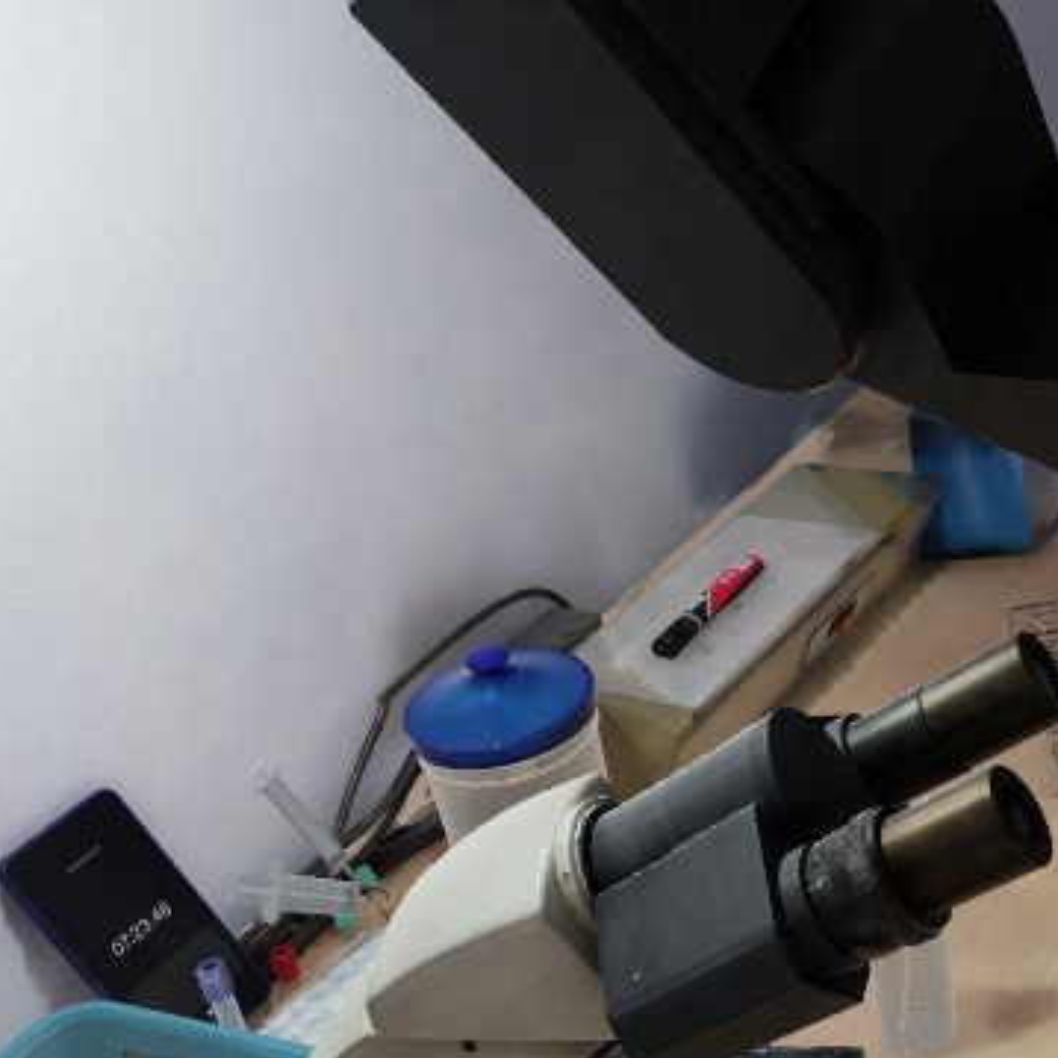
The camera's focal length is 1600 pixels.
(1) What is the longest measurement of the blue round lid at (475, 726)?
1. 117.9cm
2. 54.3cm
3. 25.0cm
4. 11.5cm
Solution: 4.
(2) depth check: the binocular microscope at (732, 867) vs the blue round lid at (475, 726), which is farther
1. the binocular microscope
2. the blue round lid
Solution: 2.
